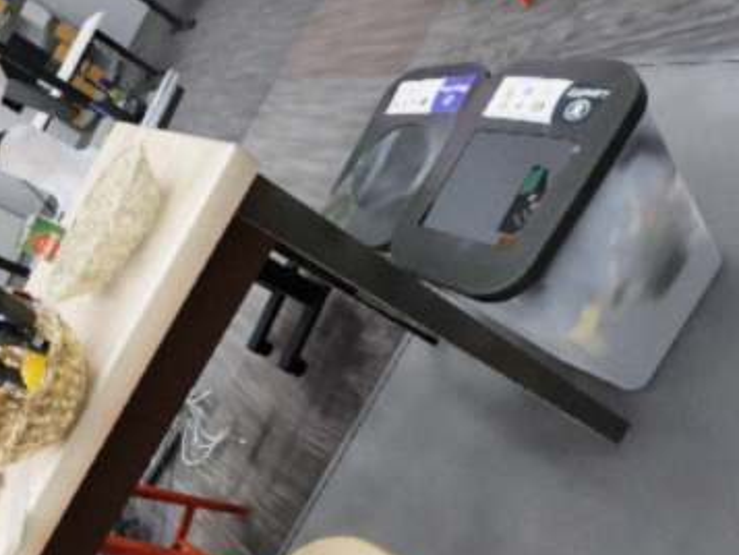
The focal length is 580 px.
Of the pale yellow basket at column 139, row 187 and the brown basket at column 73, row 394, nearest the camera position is the brown basket.
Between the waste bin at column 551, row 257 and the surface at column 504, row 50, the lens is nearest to the waste bin at column 551, row 257.
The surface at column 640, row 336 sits 116.7cm from the camera.
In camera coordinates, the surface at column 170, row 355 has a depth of 62.5cm.
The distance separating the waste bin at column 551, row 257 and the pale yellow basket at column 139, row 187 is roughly 57.6cm.
